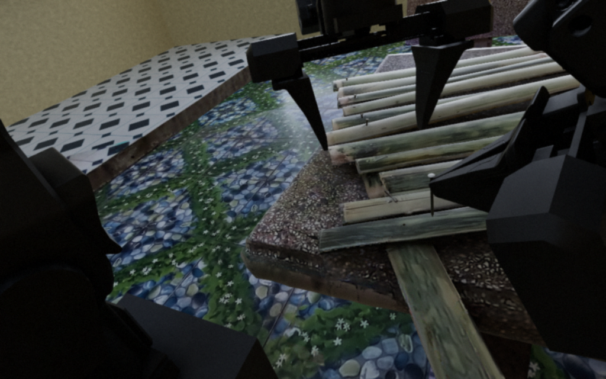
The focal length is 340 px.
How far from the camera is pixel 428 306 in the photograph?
0.22 meters

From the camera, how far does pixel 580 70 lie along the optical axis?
112 millimetres

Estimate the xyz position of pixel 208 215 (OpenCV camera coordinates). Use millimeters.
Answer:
(-397, 110, 1418)

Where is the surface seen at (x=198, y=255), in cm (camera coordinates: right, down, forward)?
(-37.6, 23.8, 122.3)

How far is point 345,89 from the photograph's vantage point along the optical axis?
50.9 cm

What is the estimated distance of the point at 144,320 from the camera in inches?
10.84

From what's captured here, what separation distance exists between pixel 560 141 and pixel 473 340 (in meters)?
0.12

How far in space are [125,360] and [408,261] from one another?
195 millimetres

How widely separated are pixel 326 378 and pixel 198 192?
1.06 metres

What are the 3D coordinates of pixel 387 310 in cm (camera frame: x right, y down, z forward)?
(22.4, 31.9, 89.5)

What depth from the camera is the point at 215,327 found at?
0.26 meters

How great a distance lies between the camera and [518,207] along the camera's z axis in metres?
0.11

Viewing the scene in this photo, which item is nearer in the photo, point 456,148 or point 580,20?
point 580,20

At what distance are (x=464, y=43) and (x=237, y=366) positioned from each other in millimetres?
284

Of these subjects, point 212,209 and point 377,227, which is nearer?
point 377,227

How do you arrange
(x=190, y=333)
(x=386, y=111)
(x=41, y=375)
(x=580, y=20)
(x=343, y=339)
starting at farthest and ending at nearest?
(x=343, y=339), (x=386, y=111), (x=190, y=333), (x=41, y=375), (x=580, y=20)

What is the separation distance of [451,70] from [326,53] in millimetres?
99

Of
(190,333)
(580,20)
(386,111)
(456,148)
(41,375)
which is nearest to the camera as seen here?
(580,20)

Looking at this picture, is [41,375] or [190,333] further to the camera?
[190,333]

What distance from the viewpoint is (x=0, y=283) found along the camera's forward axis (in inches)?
5.10

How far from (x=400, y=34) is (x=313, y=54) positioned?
0.07 m

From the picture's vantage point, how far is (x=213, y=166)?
178.5 centimetres

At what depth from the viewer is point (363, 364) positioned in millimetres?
794
